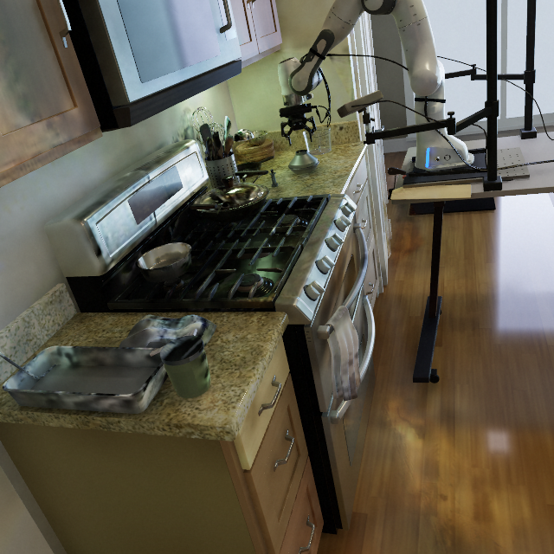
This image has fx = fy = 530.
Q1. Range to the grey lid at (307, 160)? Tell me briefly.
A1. From the viewpoint of this photo, the grey lid at (307, 160) is 7.5 feet away.

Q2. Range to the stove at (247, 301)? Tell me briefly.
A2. From the viewpoint of this photo, the stove at (247, 301) is 4.4 feet away.

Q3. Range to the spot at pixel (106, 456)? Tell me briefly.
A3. From the viewpoint of this photo, the spot at pixel (106, 456) is 4.0 feet away.

